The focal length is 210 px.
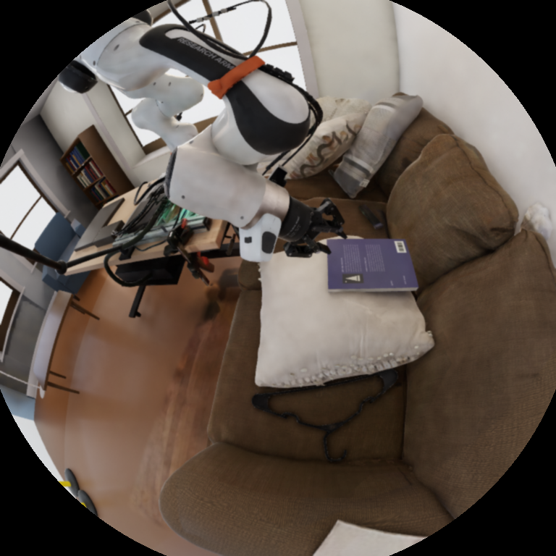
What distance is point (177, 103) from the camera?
380 millimetres

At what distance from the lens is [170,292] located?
144.3 cm

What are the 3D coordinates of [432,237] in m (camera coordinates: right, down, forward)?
(0.436, -0.115, 0.461)

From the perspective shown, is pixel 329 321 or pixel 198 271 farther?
pixel 198 271

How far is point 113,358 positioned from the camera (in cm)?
122.6

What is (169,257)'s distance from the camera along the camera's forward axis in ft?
3.054

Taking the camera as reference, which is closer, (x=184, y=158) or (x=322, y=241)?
(x=184, y=158)

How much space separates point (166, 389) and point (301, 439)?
1.010 metres

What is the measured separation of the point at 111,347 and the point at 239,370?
153.1 centimetres

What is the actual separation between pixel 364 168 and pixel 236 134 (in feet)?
2.658

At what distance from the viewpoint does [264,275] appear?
0.652m

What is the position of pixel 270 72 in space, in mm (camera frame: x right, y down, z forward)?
(-8, -227, 147)

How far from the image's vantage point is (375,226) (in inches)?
29.11

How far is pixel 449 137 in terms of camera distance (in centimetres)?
44.1

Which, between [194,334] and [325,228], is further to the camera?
[194,334]

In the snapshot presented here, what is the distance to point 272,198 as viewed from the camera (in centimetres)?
27.2

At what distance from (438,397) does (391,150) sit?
995mm

